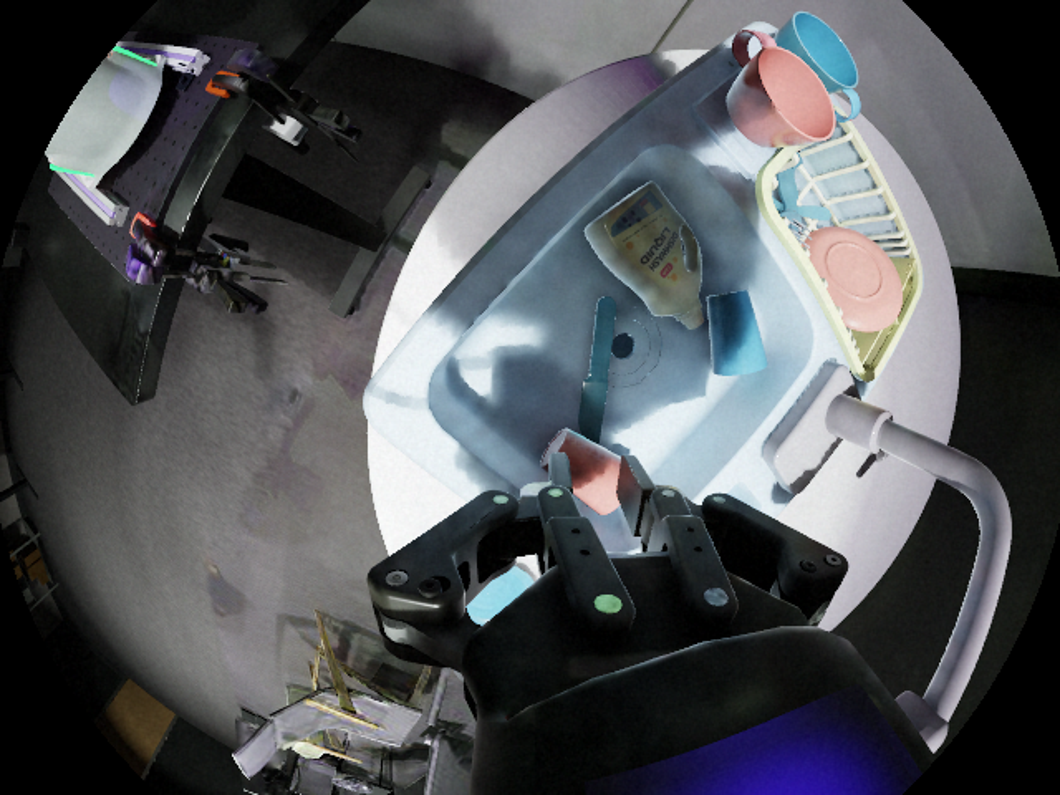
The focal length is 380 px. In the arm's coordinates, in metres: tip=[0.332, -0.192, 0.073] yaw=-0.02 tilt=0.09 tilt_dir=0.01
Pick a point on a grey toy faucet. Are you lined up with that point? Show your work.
Grey toy faucet: pixel (845, 416)
Going straight down, the gripper lands at: (561, 418)
Offset right in the image ≈ 0.162 m
Offset up in the image ≈ 0.031 m
Image right, in the arm's axes = (cos(yaw), sin(yaw)) = (cos(-0.02), sin(-0.02)) = (1.000, -0.020)
Image up, in the arm's axes = (-sin(yaw), cos(yaw)) = (0.020, 1.000)
Move = offset right × image right + offset up × image up = 0.162 × (1.000, -0.020) + 0.031 × (0.020, 1.000) = (0.163, 0.028) m
Goal = tip + move = (0.332, -0.192) + (0.163, 0.028) = (0.495, -0.164) m
Length of the move = √(0.163² + 0.028²) = 0.165 m
Lined up (within 0.02 m)? 0.165 ≥ 0.02, so no
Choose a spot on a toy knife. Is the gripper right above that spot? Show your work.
Toy knife: pixel (597, 370)
Going straight down, the gripper lands at: (561, 418)
Offset right in the image ≈ 0.021 m
Offset up in the image ≈ 0.034 m
Image right, in the arm's axes = (cos(yaw), sin(yaw)) = (cos(-0.02), sin(-0.02)) = (1.000, -0.020)
Image up, in the arm's axes = (-sin(yaw), cos(yaw)) = (0.020, 1.000)
Move = offset right × image right + offset up × image up = 0.021 × (1.000, -0.020) + 0.034 × (0.020, 1.000) = (0.022, 0.034) m
Goal = tip + move = (0.332, -0.192) + (0.022, 0.034) = (0.354, -0.158) m
Length of the move = √(0.022² + 0.034²) = 0.040 m
Lined up (within 0.02 m)? 0.040 ≥ 0.02, so no
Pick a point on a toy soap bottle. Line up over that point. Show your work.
Toy soap bottle: pixel (616, 234)
Going straight down, the gripper lands at: (561, 418)
Offset right in the image ≈ 0.020 m
Offset up in the image ≈ 0.118 m
Image right, in the arm's axes = (cos(yaw), sin(yaw)) = (cos(-0.02), sin(-0.02)) = (1.000, -0.020)
Image up, in the arm's axes = (-sin(yaw), cos(yaw)) = (0.020, 1.000)
Move = offset right × image right + offset up × image up = 0.020 × (1.000, -0.020) + 0.118 × (0.020, 1.000) = (0.022, 0.118) m
Goal = tip + move = (0.332, -0.192) + (0.022, 0.118) = (0.354, -0.074) m
Length of the move = √(0.022² + 0.118²) = 0.120 m
Lined up already (within 0.02 m)? 0.120 ≥ 0.02, so no
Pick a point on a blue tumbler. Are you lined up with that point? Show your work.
Blue tumbler: pixel (746, 356)
Going straight down, the gripper lands at: (561, 418)
Offset right in the image ≈ 0.113 m
Offset up in the image ≈ 0.054 m
Image right, in the arm's axes = (cos(yaw), sin(yaw)) = (cos(-0.02), sin(-0.02)) = (1.000, -0.020)
Image up, in the arm's axes = (-sin(yaw), cos(yaw)) = (0.020, 1.000)
Move = offset right × image right + offset up × image up = 0.113 × (1.000, -0.020) + 0.054 × (0.020, 1.000) = (0.114, 0.052) m
Goal = tip + move = (0.332, -0.192) + (0.114, 0.052) = (0.446, -0.140) m
Length of the move = √(0.114² + 0.052²) = 0.125 m
Lined up (within 0.02 m)? 0.125 ≥ 0.02, so no
